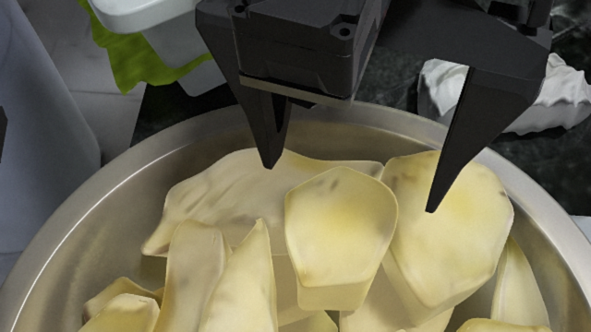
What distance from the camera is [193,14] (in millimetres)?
422

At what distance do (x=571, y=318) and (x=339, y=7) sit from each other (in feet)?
0.818

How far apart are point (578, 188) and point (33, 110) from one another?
1.013 m

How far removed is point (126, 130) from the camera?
5.420ft

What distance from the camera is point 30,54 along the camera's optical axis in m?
1.165

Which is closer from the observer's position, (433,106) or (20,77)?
(433,106)

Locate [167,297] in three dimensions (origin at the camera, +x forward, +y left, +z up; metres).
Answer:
(0.308, 0.059, -0.061)

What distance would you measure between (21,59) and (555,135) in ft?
3.069

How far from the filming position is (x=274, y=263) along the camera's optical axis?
14.37 inches

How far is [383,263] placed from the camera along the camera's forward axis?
33.8 cm

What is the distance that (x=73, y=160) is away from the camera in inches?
56.55

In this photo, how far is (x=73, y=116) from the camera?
56.22 inches

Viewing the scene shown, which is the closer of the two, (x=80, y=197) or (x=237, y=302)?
(x=237, y=302)

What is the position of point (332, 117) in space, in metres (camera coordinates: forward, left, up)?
(0.361, -0.020, 0.026)

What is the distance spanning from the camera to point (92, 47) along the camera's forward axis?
1.790m

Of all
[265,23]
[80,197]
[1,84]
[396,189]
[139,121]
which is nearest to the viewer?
[265,23]

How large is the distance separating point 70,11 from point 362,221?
5.780 ft

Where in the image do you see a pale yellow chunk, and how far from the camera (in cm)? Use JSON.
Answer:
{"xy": [334, 276], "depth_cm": 28.1}
